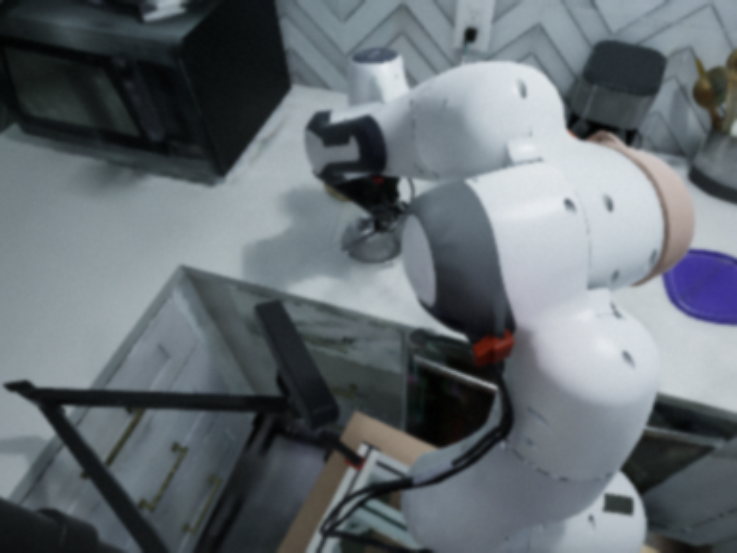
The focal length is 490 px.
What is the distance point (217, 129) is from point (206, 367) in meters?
0.56

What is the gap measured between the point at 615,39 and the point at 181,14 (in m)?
0.84

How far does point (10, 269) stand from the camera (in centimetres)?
100.5

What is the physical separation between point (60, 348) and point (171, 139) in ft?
1.48

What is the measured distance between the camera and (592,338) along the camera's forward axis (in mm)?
311

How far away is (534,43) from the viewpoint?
104.2 centimetres

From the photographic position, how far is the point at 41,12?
0.93 m

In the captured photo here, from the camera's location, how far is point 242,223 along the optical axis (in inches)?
41.42

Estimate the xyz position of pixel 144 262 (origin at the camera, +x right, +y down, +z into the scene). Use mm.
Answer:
(-436, -28, 1001)

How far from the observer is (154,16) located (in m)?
0.88

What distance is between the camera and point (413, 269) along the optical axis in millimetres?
335

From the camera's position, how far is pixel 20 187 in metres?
1.15

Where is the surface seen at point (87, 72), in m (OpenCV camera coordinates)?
(-0.529, -0.387, 0.971)

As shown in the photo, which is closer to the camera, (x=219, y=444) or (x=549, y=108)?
(x=549, y=108)

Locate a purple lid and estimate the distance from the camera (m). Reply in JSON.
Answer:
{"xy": [707, 279], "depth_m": 0.907}

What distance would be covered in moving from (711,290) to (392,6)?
0.89 metres

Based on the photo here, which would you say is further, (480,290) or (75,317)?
(75,317)

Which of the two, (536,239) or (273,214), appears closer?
(536,239)

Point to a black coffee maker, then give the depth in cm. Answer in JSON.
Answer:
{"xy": [609, 79], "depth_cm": 88.1}
